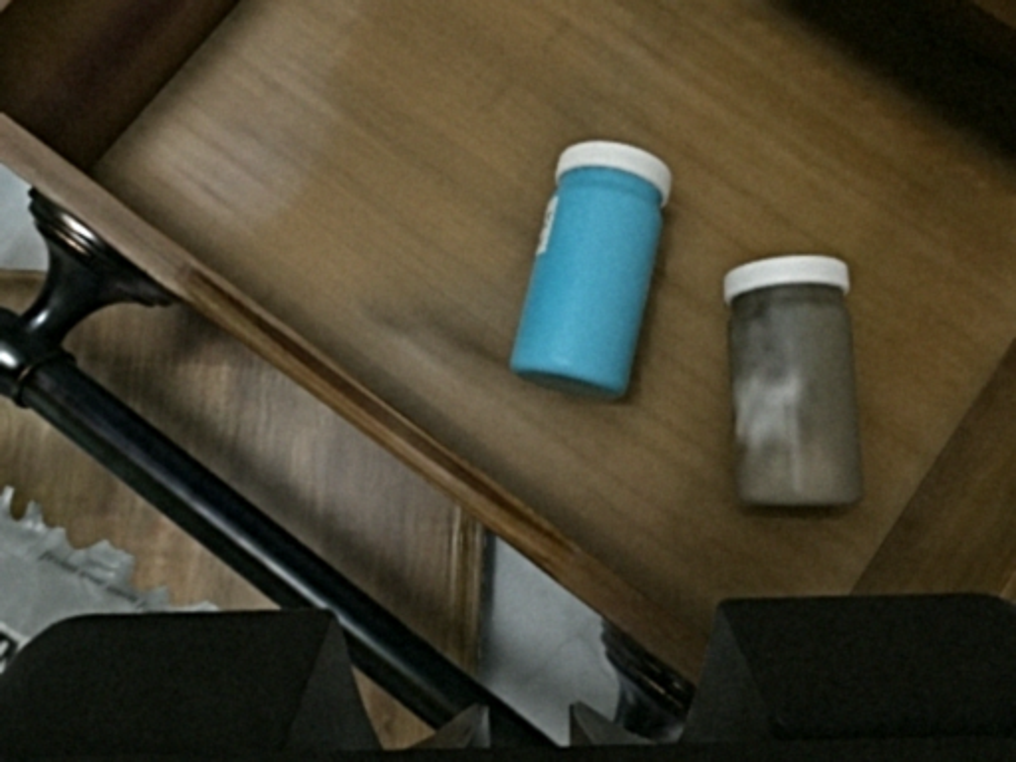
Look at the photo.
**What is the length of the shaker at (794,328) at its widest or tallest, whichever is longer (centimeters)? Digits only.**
7.4

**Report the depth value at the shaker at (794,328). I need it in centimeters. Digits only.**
25.3

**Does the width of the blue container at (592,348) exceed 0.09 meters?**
No

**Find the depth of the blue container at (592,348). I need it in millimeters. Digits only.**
251

